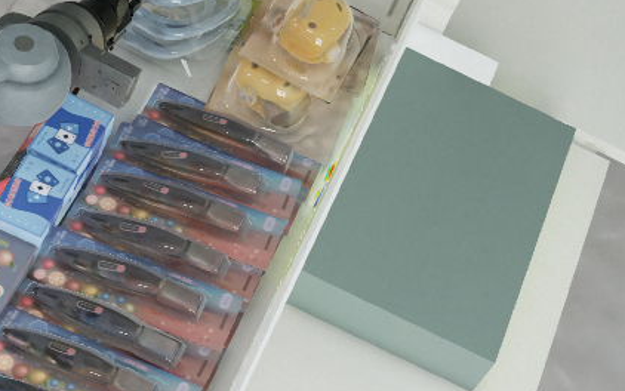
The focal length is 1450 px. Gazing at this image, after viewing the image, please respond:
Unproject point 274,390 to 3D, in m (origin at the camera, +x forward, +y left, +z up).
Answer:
(1.583, 0.041, -0.211)

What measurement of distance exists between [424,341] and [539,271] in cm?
22.9

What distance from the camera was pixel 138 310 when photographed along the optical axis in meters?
1.520

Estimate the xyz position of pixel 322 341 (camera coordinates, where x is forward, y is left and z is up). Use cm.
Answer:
(163.0, -1.1, -16.3)

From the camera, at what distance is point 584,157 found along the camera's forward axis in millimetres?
1869

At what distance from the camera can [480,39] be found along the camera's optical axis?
6.314ft

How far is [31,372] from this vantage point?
1457 mm

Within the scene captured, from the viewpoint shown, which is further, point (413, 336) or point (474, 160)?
point (474, 160)

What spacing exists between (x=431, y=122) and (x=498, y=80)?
0.196m

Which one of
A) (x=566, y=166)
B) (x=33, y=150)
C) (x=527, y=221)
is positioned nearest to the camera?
(x=33, y=150)

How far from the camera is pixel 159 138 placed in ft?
5.450

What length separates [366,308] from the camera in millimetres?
1592

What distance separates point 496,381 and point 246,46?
0.485 metres

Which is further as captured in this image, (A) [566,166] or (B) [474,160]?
(A) [566,166]

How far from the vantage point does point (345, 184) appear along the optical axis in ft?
5.436

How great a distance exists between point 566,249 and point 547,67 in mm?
278

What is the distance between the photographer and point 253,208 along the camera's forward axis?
1.626 meters

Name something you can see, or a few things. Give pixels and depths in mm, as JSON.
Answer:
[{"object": "blue box", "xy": [33, 179], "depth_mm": 1528}]
